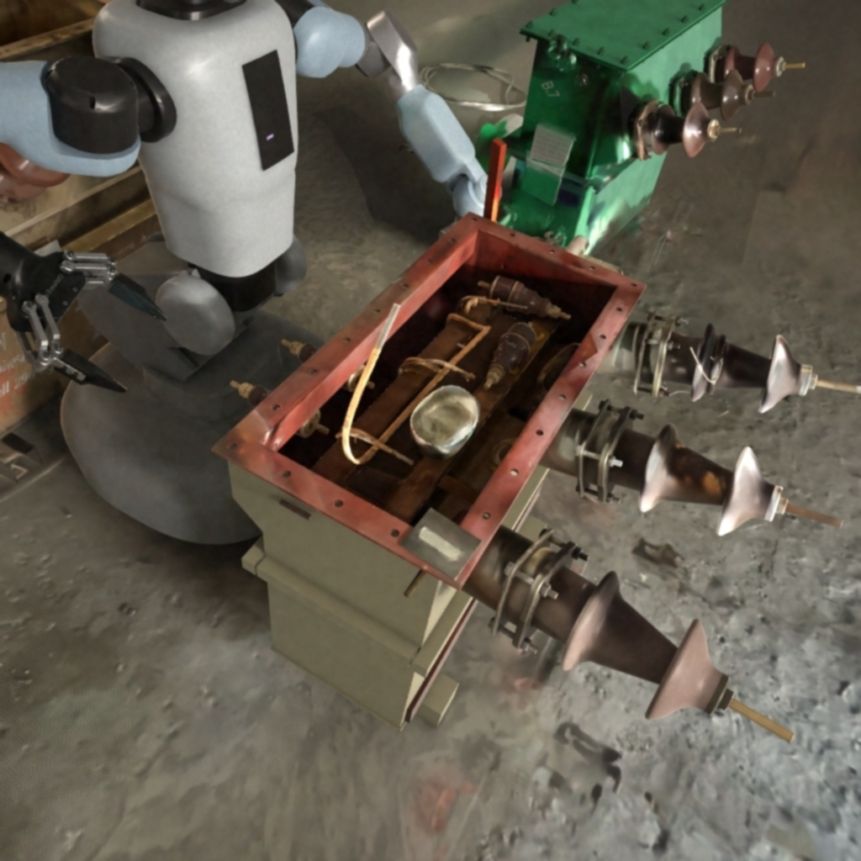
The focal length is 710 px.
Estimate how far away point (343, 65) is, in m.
1.296
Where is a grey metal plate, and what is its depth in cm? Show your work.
Pixel: (452, 541)
Endpoints: (414, 526), (468, 560)
Size in pixels = sqrt((468 - 414)^2 + (560 - 526)^2) = 64 px
Physical size ≈ 7.4 cm
Depth = focal length * physical size / size in pixels = 710 * 7.4 / 64 = 82.1 cm
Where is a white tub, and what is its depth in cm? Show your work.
Pixel: (434, 420)
Endpoints: (418, 405), (468, 438)
Size in pixels = sqrt((468 - 418)^2 + (438 - 405)^2) = 60 px
Physical size ≈ 8.8 cm
Depth = focal length * physical size / size in pixels = 710 * 8.8 / 60 = 104.1 cm
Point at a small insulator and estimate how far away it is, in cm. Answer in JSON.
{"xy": [516, 345], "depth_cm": 113.7}
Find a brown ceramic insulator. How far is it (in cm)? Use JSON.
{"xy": [528, 296], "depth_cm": 124.7}
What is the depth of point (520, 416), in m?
1.198
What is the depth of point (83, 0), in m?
1.446
